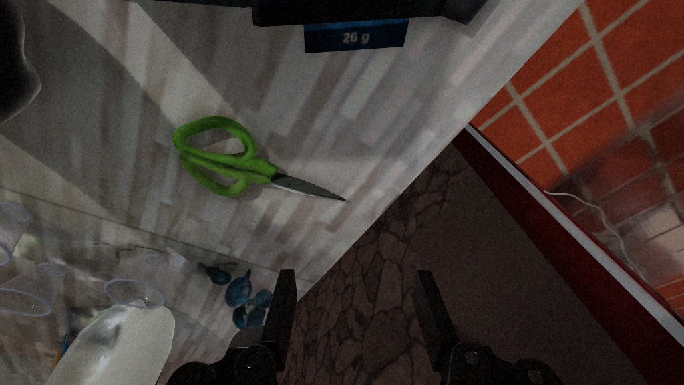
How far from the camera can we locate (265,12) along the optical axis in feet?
0.286

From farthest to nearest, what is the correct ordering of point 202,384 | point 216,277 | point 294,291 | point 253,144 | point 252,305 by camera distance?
point 252,305 → point 216,277 → point 253,144 → point 294,291 → point 202,384

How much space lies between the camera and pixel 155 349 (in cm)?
29.5

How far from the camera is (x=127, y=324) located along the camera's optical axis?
0.941ft

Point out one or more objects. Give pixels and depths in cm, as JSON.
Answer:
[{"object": "green handled scissors", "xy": [222, 162], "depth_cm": 19.5}, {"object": "clear plastic cup", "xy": [18, 299], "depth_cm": 26.5}]

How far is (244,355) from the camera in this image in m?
0.090

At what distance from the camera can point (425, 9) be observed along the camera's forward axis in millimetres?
135

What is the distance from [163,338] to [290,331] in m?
0.284

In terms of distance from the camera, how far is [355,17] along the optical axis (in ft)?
0.362

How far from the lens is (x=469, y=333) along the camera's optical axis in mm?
103

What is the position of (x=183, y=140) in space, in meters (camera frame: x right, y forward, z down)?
(-0.112, 0.184, -0.037)

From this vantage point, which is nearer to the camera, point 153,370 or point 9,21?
point 9,21

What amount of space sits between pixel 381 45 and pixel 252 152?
0.369 feet

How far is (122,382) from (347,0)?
379 mm

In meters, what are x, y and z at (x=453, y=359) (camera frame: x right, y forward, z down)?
(0.038, 0.089, 0.057)

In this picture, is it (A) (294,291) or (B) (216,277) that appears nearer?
(A) (294,291)

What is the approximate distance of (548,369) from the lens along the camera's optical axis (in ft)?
0.282
